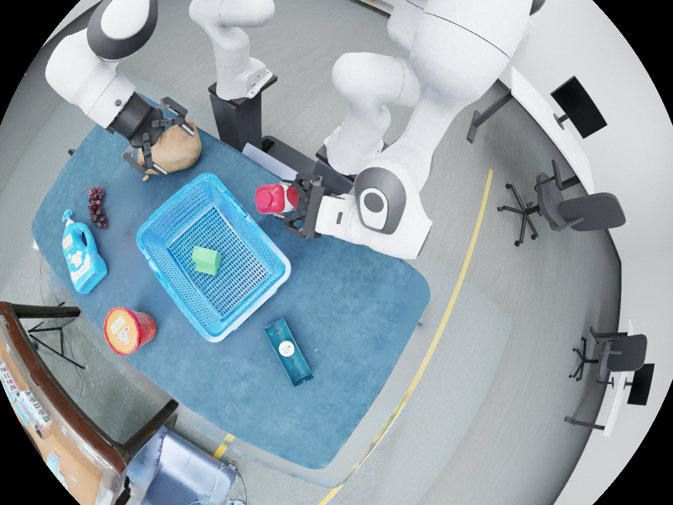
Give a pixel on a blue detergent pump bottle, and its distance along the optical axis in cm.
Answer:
[92,269], 44.3 cm

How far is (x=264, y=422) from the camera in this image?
55.4cm

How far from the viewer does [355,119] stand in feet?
1.732

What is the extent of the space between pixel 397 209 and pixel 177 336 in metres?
0.623

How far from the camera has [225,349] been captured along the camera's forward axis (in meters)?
0.574

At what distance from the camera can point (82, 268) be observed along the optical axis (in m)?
0.430

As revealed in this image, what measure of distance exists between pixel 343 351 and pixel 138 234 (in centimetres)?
62.3

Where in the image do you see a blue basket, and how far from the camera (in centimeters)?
[213, 331], 50.4 centimeters

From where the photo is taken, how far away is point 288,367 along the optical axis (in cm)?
59.7

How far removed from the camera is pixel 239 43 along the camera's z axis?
0.497 metres

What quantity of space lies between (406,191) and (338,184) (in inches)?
19.28

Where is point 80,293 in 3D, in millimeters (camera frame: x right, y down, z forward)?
(-802, 129, 468)

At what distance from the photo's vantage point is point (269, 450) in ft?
1.759

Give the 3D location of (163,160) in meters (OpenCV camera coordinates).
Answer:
(-0.474, -0.252, 0.532)

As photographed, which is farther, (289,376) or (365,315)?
(365,315)

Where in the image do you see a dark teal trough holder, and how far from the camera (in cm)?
(275,331), 61.4 cm

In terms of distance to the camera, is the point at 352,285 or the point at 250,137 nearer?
the point at 352,285

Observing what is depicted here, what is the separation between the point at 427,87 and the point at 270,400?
2.444ft

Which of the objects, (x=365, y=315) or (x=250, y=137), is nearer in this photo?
(x=365, y=315)

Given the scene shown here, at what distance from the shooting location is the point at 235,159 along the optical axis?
67.6 cm
